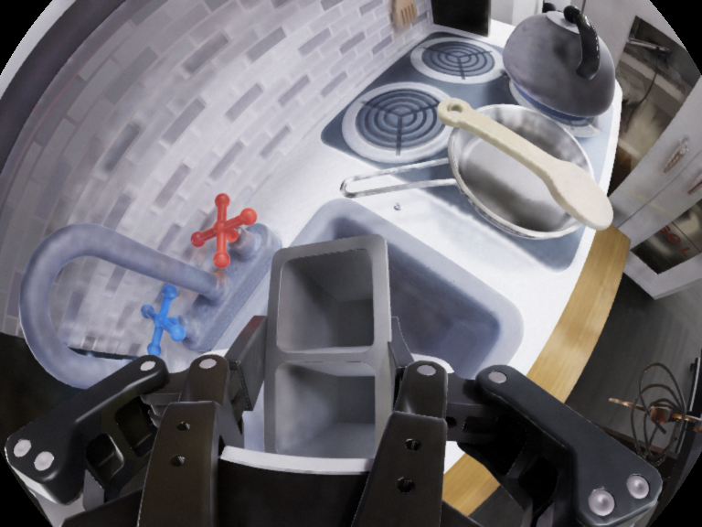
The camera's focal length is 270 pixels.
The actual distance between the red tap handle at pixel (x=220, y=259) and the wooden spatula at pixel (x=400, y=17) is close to 0.326 m.
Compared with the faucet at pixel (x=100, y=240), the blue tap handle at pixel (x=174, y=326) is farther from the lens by 0.062 m.
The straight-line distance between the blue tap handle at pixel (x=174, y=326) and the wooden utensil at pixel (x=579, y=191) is 0.296 m.
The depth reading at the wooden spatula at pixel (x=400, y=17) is 0.228 m.
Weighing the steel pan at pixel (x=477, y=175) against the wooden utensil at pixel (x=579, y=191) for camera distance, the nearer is the wooden utensil.
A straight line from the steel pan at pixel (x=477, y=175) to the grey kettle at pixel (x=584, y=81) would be 0.141 m long.
